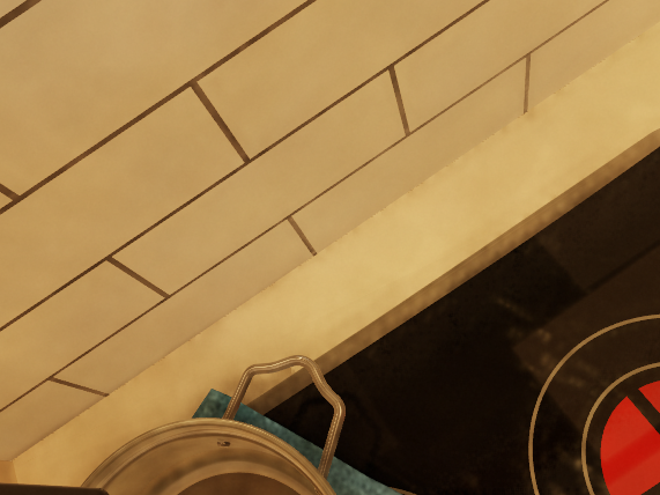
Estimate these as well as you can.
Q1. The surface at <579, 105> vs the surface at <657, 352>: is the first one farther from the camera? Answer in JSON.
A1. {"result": true}

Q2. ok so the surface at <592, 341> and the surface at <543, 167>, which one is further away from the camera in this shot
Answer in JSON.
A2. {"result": "surface at <543, 167>"}

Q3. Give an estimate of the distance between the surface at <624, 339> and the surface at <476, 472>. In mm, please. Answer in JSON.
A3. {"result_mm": 63}

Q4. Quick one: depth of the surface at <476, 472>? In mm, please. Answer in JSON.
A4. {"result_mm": 194}

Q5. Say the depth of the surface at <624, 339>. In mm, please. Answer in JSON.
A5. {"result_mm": 198}

